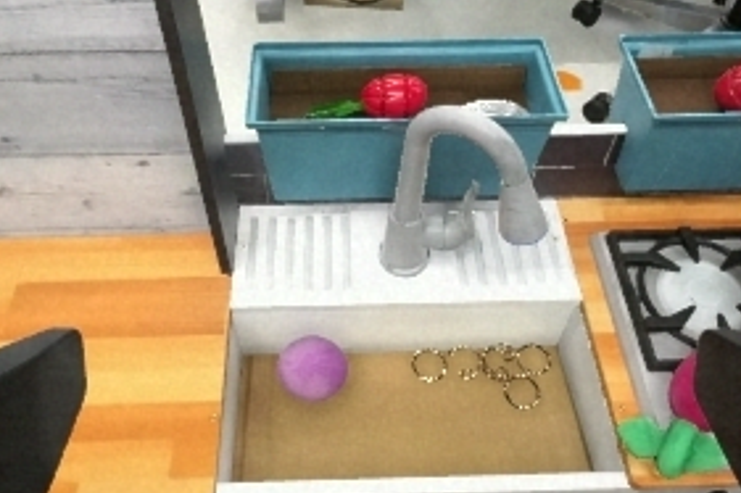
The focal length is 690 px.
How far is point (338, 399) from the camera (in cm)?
67.4
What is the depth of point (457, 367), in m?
0.697
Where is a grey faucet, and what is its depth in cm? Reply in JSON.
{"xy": [402, 246], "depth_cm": 62.1}
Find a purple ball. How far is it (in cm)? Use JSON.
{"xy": [307, 359], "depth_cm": 64.5}
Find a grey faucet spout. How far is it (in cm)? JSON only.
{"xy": [523, 220], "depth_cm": 50.6}
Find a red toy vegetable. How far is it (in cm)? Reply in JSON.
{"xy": [391, 90], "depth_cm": 58.9}
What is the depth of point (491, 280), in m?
0.648
